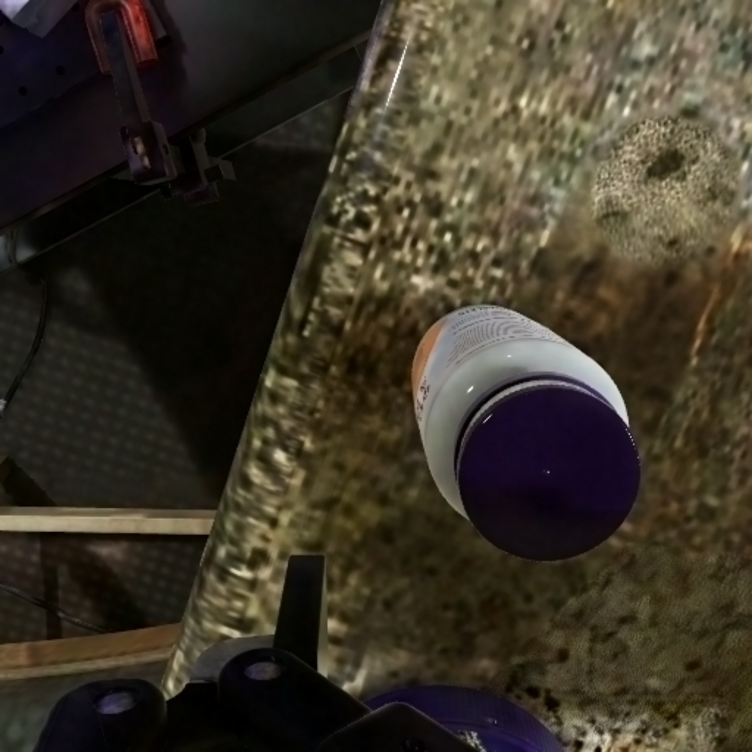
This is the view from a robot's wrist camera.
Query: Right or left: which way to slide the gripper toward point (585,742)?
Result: right
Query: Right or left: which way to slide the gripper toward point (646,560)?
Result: right
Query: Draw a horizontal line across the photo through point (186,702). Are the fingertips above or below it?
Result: above
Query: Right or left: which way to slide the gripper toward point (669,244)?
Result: right
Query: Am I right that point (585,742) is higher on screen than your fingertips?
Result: no
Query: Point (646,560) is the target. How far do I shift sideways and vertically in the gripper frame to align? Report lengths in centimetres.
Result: right: 6.5cm; down: 4.8cm
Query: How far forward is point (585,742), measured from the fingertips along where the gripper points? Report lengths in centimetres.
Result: approx. 10.6cm
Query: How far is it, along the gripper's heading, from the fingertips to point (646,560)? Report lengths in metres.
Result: approx. 0.106m
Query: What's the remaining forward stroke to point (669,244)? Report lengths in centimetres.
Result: approx. 10.5cm
